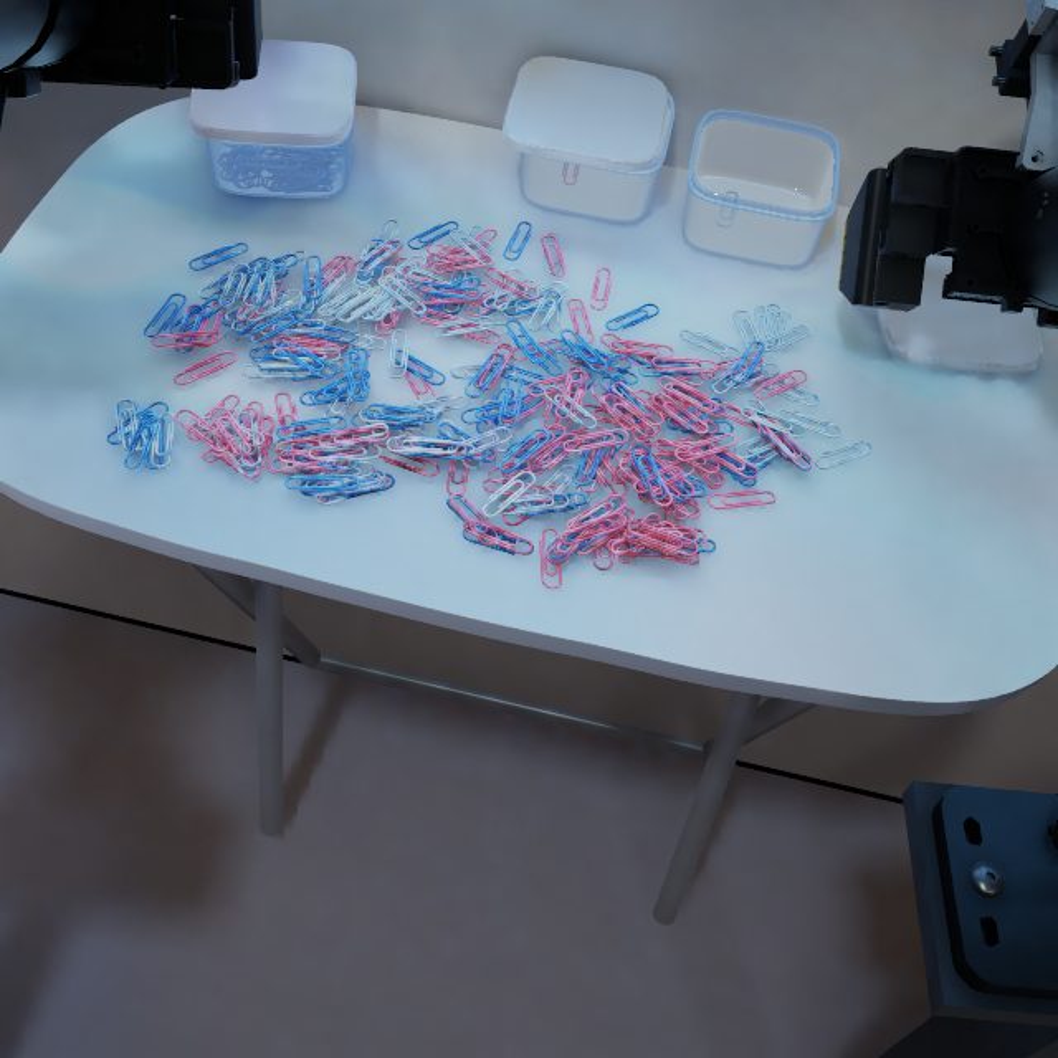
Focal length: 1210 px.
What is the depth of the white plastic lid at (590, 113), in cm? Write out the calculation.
Actual size ≈ 8.0 cm
Edges: (509, 99), (662, 127)
Apparent size = √((662 − 509)² + (127 − 99)²) = 156 px
Distance = focal length × actual size ÷ apparent size = 1210 × 8.0 ÷ 156 = 62.1 cm
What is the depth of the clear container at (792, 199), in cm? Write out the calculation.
Actual size ≈ 7.5 cm
Edges: (687, 175), (836, 204)
Apparent size = √((836 − 687)² + (204 − 175)²) = 152 px
Distance = focal length × actual size ÷ apparent size = 1210 × 7.5 ÷ 152 = 59.7 cm
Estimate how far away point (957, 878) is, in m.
0.413
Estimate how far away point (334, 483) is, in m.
0.515
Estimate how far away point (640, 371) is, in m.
0.567
